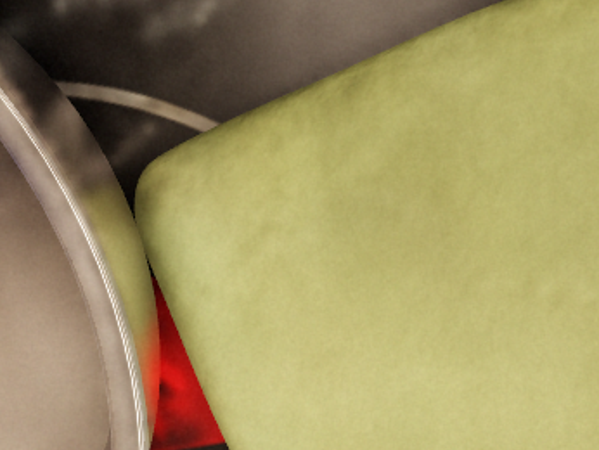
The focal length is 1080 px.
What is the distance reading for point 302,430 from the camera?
118mm

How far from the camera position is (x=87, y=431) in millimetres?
122

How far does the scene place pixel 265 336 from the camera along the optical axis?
0.115 m

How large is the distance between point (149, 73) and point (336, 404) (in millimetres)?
41

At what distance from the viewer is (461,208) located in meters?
0.109

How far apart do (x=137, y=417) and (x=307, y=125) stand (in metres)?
0.036

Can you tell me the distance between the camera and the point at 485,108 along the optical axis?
10.6 centimetres

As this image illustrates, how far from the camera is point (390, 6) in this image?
11.0cm

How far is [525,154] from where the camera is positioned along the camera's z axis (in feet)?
0.350

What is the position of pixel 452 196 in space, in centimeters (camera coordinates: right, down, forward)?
(1.5, -0.3, 10.9)

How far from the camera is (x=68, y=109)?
0.358 ft

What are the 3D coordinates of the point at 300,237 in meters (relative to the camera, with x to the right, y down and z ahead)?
(0.000, 0.001, 0.112)

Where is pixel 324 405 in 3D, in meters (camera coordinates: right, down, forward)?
(0.003, 0.020, 0.116)

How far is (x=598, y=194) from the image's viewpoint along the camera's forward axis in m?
0.107
